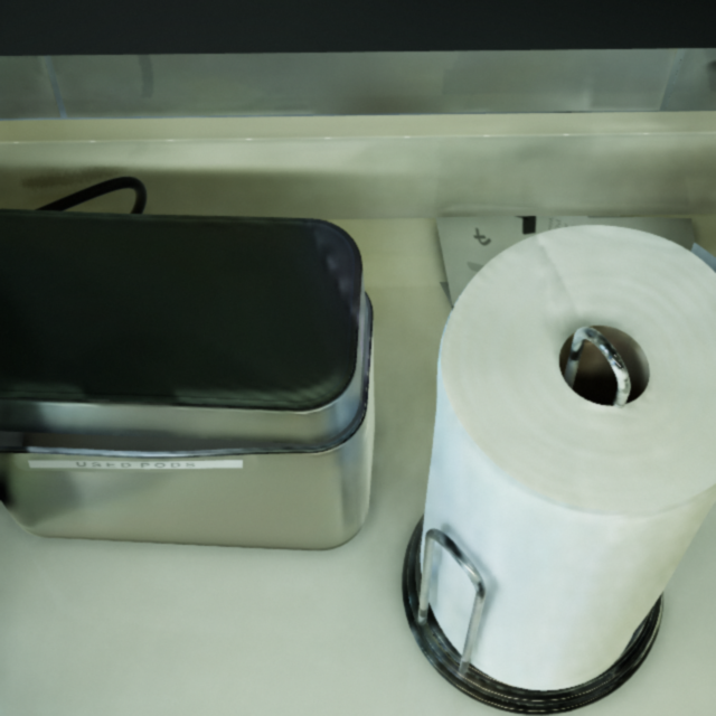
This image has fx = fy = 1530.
How far away from the viewer does point <596, 488> sit?
about 66.8 cm
Camera-wise, point <503, 694> or point <526, 499>, which is closer?
point <526, 499>
Which of the two, point <270, 443> or point <83, 408>, is further from the camera?
point <270, 443>
Not the pixel distance, the real one: how far is point <526, 499> from point <270, 443>?
about 37.0 cm
Point <501, 239> vs point <342, 298>: is the first one nearer the camera?
no
